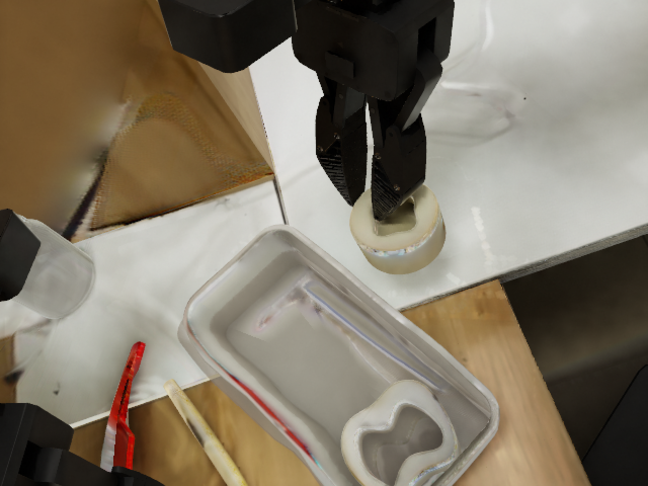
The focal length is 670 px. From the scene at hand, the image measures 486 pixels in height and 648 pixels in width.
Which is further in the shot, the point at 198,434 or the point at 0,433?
the point at 198,434

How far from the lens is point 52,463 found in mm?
350

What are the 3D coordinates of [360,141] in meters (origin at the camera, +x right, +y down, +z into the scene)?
(0.026, -0.071, 0.472)

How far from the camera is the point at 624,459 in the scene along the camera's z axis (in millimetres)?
908

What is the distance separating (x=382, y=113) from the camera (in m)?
0.418

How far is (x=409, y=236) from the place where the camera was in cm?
47.5

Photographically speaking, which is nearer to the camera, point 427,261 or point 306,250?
point 427,261

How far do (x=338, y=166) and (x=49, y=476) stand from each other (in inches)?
10.44

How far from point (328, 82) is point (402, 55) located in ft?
0.286

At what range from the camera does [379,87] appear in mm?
381

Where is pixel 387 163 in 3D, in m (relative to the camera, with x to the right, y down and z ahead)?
(0.041, -0.051, 0.437)

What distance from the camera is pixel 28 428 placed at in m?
0.347

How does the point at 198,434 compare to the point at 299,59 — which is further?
the point at 198,434

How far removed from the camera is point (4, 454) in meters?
0.336

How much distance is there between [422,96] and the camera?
393mm

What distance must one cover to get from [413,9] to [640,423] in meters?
0.772

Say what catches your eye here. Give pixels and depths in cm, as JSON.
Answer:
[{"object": "white silicone mold", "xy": [366, 421], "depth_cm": 51.2}, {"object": "cream stick", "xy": [199, 432], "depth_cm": 58.1}]

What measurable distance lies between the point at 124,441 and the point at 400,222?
31.9 centimetres
